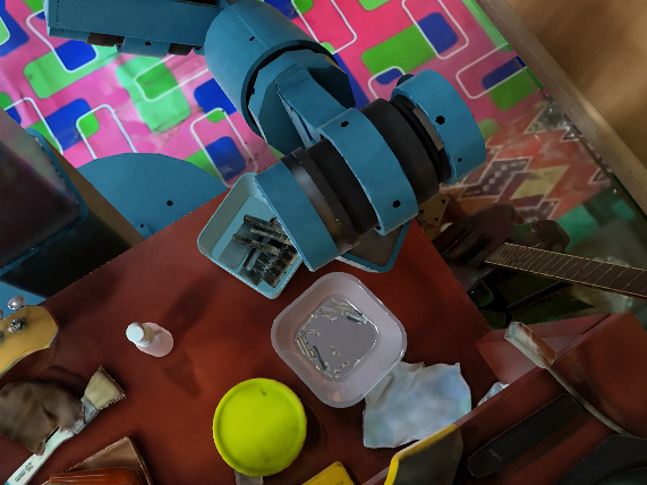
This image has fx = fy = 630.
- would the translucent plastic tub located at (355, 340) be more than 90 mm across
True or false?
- true
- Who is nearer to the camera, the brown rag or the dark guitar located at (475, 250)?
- The brown rag is in front.
